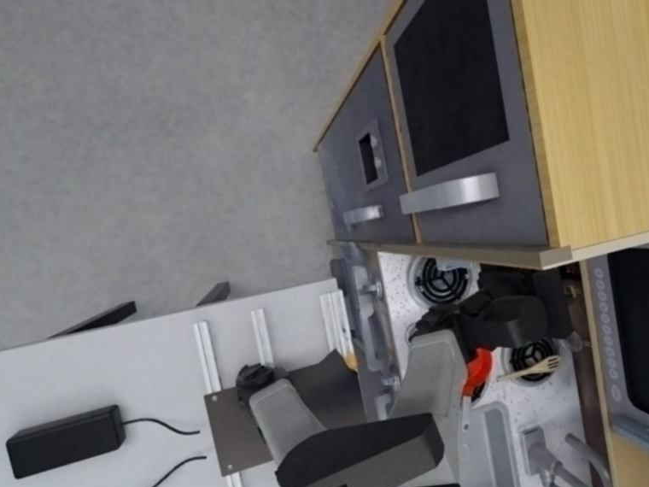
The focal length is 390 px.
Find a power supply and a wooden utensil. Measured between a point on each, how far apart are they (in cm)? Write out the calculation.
Power supply: pixel (51, 445), depth: about 53.9 cm
Wooden utensil: pixel (542, 364), depth: about 80.5 cm
Difference across the image: about 79.1 cm
Depth difference = 80.5 - 53.9 = 26.6 cm
Straight-line distance = sqrt(difference across the image^2 + depth difference^2) = sqrt(79.1^2 + 26.6^2) = 83.5 cm
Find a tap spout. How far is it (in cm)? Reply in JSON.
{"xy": [601, 468], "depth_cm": 63.6}
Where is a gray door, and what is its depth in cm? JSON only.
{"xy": [360, 198], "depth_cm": 83.3}
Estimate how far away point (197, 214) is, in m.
1.212
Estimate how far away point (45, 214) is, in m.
1.109
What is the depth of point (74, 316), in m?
1.133
